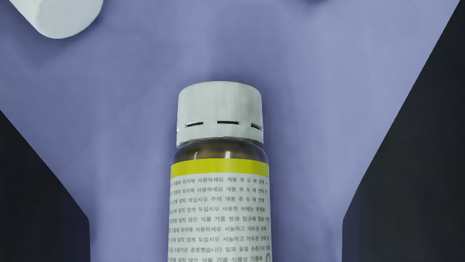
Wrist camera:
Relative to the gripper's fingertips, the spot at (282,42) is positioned 1.8 centimeters right, 5.1 centimeters up and 2.8 centimeters forward.
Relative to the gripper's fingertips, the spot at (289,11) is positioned 2.1 centimeters right, 6.1 centimeters up and 3.2 centimeters forward.
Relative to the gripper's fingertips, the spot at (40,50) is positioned 5.4 centimeters left, 4.8 centimeters up and 2.7 centimeters forward.
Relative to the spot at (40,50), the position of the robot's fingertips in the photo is lower.
